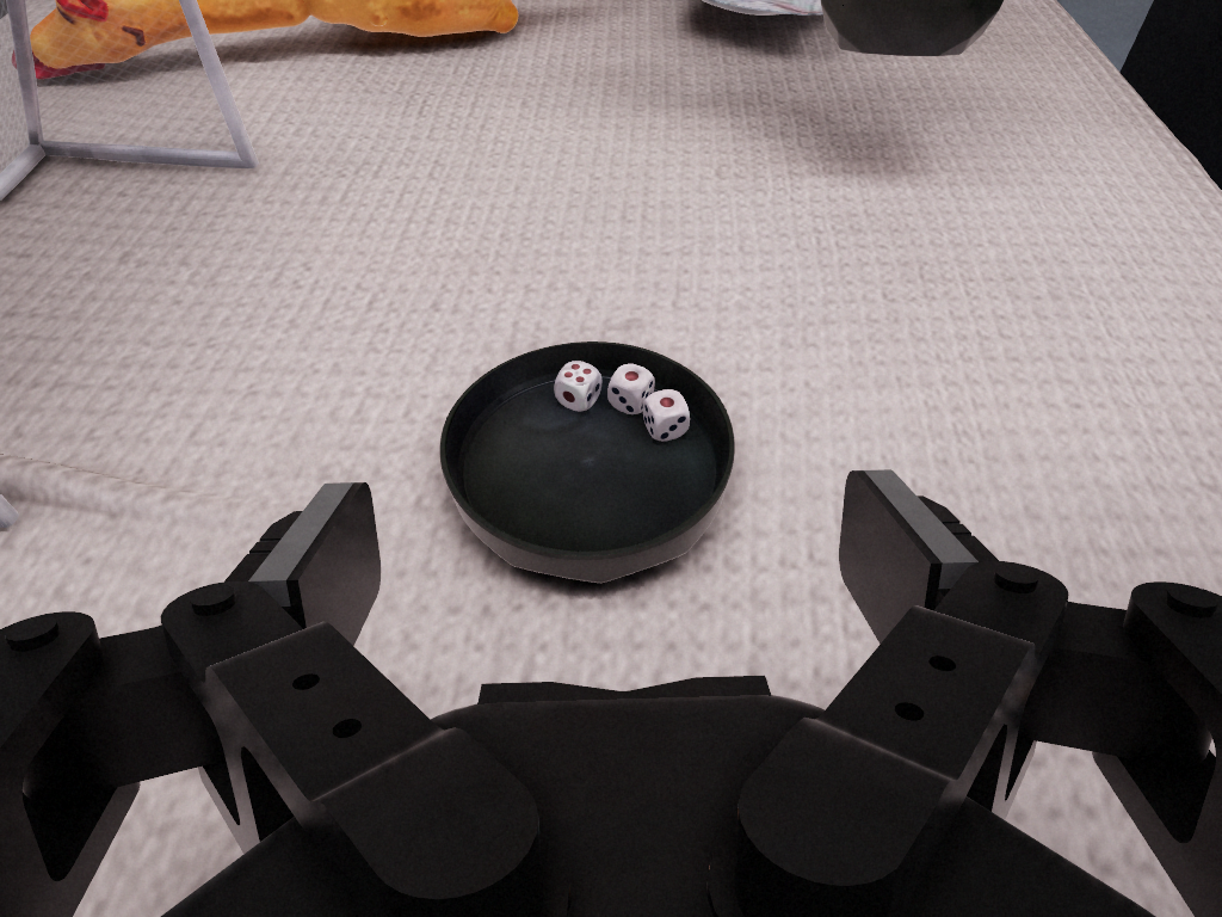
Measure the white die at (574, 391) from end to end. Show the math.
Physical size: about 1.5 cm
Edges: (566, 408), (588, 364)
Apparent size = sqrt((588 - 566)^2 + (408 - 364)^2) = 49 px
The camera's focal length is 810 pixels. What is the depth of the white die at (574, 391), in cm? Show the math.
Depth = focal length * physical size / apparent size = 810 * 1.5 / 49 = 24.8 cm
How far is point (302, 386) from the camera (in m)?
0.266
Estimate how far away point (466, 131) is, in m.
0.380
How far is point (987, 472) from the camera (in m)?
0.243
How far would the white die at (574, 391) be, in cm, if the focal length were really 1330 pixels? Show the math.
Depth = focal length * physical size / apparent size = 1330 * 1.5 / 49 = 40.7 cm
